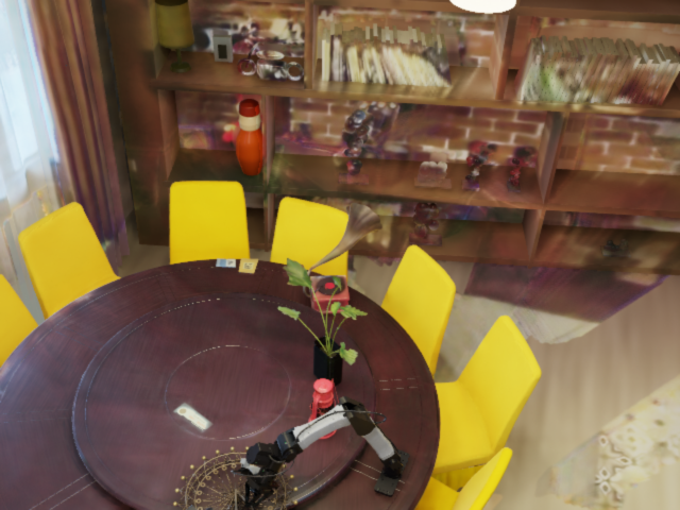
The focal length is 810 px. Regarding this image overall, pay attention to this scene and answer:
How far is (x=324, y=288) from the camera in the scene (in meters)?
3.606

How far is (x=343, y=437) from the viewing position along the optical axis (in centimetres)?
302.0

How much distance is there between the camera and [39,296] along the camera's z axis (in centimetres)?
390.8

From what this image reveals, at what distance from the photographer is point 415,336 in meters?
3.837

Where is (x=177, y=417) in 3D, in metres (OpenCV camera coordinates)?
(-0.611, 0.611, 3.069)

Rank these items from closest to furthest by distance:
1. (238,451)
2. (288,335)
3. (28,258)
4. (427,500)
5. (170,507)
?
(170,507)
(238,451)
(427,500)
(288,335)
(28,258)

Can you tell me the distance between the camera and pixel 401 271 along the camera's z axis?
386.9 cm

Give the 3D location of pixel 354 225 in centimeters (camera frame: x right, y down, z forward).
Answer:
(6.0, -12.2, 339.1)

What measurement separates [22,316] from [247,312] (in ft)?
3.411

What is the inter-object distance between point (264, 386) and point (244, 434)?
9.60 inches

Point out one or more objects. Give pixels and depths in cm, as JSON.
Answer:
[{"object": "potted plant", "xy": [298, 270], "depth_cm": 323.1}]

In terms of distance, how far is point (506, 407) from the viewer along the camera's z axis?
3352 mm

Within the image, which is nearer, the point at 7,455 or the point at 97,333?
the point at 7,455

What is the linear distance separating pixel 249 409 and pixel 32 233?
4.839ft

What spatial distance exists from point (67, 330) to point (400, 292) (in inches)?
59.71

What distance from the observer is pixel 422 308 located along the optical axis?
3.782 m

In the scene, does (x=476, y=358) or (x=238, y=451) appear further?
(x=476, y=358)

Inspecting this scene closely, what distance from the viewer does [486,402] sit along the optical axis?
351.1cm
